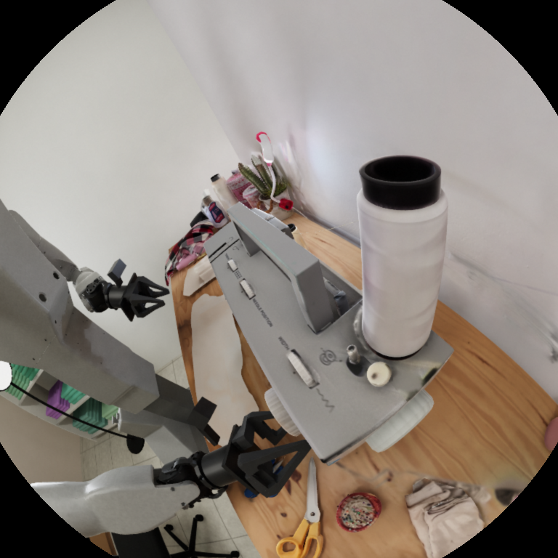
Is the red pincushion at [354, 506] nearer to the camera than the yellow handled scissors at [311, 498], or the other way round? the red pincushion
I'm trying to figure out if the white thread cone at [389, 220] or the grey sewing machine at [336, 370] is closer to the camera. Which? the white thread cone
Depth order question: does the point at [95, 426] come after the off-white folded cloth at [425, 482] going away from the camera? yep
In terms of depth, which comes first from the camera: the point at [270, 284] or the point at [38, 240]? the point at [270, 284]
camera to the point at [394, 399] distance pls 111 mm
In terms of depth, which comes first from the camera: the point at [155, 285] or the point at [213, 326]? the point at [155, 285]
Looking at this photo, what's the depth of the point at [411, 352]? 116 mm
